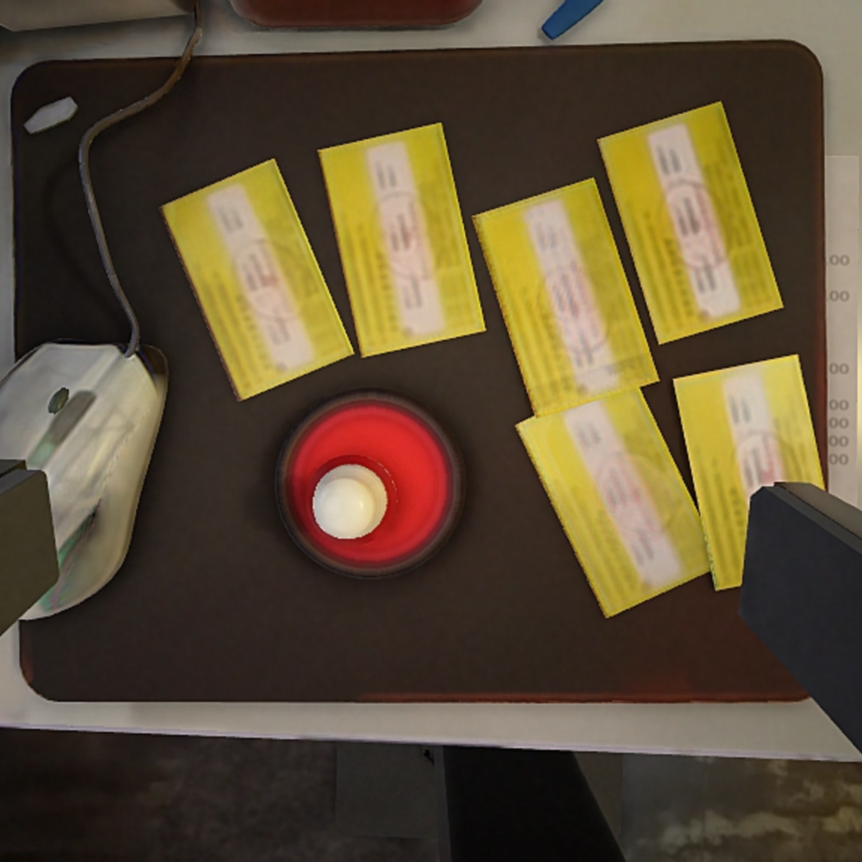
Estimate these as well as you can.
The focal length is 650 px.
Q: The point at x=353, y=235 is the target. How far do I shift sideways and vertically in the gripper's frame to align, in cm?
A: 2.3 left, 3.6 up
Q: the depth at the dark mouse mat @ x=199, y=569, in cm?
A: 28.2
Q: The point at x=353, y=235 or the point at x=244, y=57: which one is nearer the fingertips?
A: point at x=353, y=235
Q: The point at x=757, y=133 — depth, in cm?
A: 27.6
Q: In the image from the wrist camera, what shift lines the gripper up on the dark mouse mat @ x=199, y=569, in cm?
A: 8.9 left, 10.2 down
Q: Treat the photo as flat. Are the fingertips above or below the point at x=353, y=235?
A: below
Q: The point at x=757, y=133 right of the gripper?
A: yes
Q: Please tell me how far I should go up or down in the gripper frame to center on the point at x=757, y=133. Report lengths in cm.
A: 7.8 up
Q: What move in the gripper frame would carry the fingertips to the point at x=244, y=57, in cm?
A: 7.1 left, 11.0 up, 24.3 forward
